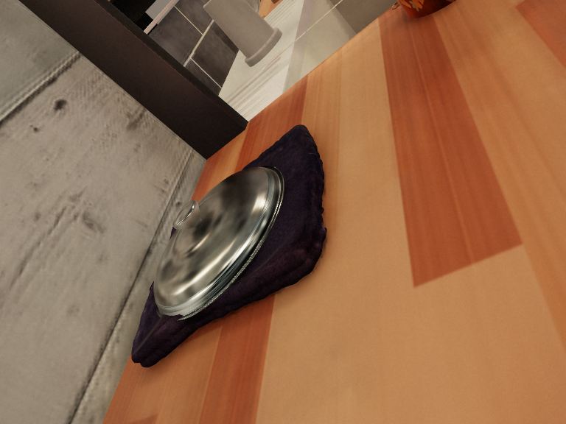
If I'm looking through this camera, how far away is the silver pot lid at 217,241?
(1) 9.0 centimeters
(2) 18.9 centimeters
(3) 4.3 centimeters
(2) 18.9 centimeters
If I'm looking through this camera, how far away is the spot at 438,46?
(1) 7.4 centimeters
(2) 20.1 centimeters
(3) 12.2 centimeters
(2) 20.1 centimeters
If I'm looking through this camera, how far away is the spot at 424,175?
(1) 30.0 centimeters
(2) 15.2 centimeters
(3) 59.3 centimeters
(2) 15.2 centimeters
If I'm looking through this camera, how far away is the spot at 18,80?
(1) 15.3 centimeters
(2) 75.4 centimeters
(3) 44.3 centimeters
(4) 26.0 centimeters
(4) 26.0 centimeters
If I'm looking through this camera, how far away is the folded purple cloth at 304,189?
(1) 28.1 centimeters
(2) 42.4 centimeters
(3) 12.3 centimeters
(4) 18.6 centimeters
(4) 18.6 centimeters
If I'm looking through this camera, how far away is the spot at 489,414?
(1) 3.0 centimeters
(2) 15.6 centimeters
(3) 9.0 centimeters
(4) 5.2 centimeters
(3) 9.0 centimeters
